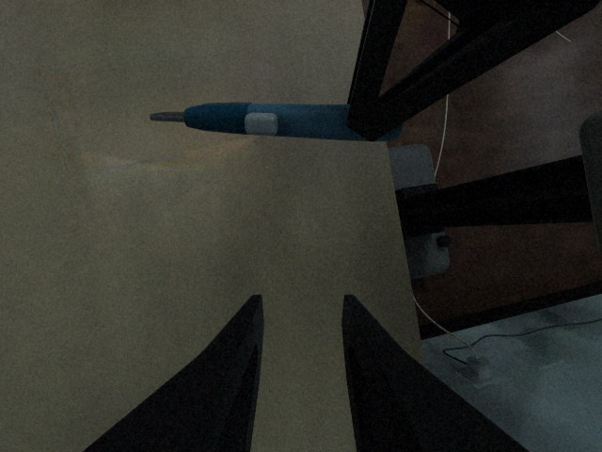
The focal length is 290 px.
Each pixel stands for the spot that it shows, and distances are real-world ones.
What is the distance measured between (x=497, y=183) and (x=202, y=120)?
602 mm

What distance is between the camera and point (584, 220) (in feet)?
1.431

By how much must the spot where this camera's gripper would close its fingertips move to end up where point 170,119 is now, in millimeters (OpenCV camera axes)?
(-62, -77, 38)

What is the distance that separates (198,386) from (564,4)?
0.136 m

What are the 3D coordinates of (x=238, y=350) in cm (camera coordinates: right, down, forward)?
(-1.3, 2.7, 6.2)

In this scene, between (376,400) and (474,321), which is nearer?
(376,400)

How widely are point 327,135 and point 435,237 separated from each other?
3.264 ft

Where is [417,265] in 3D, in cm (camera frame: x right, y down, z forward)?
(40.1, 13.5, 99.6)

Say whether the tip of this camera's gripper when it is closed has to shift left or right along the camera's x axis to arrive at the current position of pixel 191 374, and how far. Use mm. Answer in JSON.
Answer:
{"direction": "left", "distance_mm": 21}

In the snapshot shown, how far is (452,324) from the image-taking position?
1164 mm

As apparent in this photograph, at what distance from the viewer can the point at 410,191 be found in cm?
90.7

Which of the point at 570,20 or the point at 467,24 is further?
the point at 467,24

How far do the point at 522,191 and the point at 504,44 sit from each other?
0.548 metres

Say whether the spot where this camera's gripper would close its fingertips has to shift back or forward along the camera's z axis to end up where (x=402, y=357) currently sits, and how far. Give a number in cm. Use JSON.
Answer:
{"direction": "back", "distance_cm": 3.8}

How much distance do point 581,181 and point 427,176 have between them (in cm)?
59.1

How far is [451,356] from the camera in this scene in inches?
36.23

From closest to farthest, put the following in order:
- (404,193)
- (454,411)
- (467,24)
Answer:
(454,411)
(467,24)
(404,193)

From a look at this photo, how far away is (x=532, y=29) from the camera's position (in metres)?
0.089

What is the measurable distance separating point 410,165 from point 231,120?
978 mm

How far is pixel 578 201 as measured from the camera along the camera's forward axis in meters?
0.440

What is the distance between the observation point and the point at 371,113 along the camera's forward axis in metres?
0.119

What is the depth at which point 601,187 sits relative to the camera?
29.9cm

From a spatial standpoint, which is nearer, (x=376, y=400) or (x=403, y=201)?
(x=376, y=400)

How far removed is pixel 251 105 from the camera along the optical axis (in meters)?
0.131

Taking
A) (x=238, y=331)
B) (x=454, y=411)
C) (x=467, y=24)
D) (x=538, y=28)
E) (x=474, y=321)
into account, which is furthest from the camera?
(x=474, y=321)

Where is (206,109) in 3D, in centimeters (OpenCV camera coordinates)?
(-4.3, -5.3, 13.1)

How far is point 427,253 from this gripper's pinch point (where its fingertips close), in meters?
1.010
